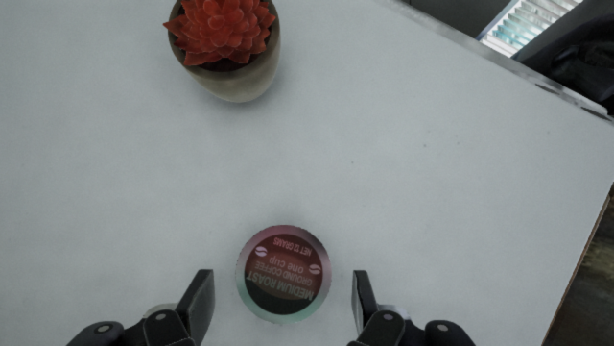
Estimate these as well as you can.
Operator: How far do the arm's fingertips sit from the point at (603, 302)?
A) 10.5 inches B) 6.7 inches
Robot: A
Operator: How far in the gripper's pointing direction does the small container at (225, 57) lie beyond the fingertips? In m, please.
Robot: 0.024 meters
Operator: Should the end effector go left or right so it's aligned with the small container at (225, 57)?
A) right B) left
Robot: B
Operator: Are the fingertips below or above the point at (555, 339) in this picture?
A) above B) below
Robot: A
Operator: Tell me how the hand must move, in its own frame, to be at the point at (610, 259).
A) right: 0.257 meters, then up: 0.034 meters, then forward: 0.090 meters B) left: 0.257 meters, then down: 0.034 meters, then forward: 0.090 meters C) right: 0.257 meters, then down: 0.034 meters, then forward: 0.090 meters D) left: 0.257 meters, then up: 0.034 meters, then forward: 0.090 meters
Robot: C
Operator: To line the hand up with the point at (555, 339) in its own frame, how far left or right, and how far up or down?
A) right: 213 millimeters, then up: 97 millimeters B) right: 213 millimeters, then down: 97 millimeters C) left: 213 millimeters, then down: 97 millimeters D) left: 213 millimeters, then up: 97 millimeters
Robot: B
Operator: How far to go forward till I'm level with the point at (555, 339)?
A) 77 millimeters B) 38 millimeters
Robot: A
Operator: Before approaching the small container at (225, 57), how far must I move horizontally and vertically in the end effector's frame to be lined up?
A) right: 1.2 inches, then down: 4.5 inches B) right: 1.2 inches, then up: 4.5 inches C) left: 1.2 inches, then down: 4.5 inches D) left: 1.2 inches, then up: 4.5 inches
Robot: D
